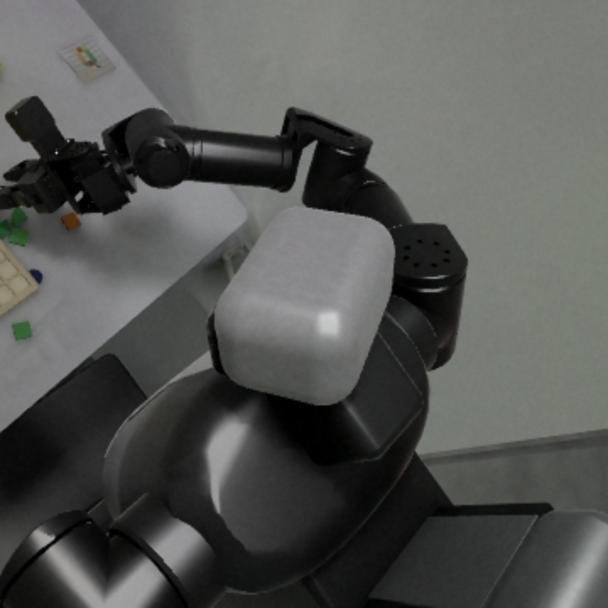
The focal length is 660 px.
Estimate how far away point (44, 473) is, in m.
1.452
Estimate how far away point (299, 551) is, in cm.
52.8
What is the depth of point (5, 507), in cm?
139.6
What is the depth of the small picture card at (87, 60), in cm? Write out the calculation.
Physical size ≈ 7.8 cm
Opposite edges: (74, 44), (101, 77)
Apparent size = √((101 − 74)² + (77 − 44)²) = 43 px
Depth = focal length × physical size / apparent size = 660 × 7.8 / 43 = 119.7 cm
